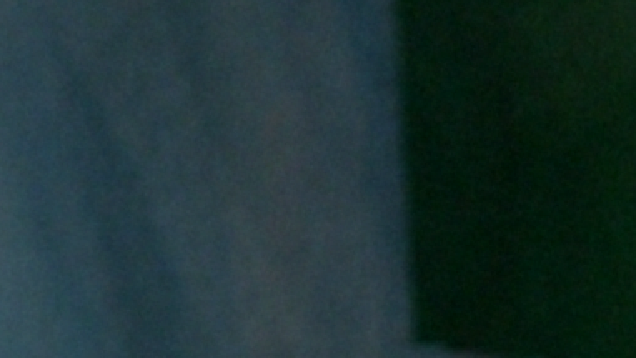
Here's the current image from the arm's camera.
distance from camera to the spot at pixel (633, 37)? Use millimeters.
about 23 millimeters

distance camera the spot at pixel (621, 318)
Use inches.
about 1 inch

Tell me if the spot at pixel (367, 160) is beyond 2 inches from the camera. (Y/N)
N

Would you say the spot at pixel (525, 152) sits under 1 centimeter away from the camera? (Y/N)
N

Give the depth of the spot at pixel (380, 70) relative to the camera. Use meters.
about 0.02 meters

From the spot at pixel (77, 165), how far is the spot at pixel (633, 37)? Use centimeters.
about 1 centimeter

